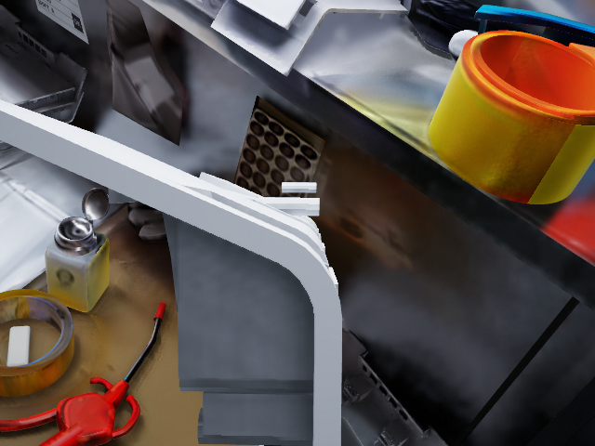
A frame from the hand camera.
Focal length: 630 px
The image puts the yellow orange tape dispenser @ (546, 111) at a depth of 29.8 centimetres.
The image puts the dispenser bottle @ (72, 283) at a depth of 66.6 centimetres.
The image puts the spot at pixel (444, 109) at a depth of 34.0 centimetres.
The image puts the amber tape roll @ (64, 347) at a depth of 62.5 centimetres.
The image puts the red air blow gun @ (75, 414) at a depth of 59.3 centimetres.
